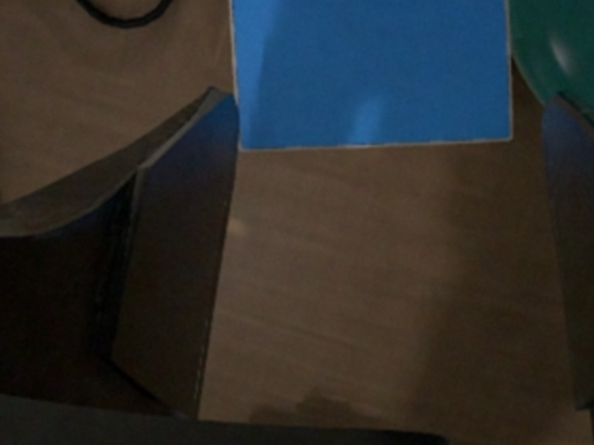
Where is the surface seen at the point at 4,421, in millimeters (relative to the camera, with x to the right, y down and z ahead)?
(-14, 10, 33)

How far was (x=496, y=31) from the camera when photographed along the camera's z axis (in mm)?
161

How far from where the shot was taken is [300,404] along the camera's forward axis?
0.984ft

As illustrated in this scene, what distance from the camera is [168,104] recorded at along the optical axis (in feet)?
0.896

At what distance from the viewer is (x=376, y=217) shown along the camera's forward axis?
27.4cm

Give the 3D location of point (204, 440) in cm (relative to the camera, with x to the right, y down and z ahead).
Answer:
(-0.4, 1.0, 3.2)

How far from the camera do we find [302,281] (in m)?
0.285

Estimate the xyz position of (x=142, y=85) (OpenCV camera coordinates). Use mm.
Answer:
(-61, -53, 273)

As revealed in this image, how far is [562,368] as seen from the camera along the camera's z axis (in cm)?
28.1

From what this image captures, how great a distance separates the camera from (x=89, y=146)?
28.2 centimetres

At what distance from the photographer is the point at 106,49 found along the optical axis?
271mm

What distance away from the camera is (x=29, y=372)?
0.236ft
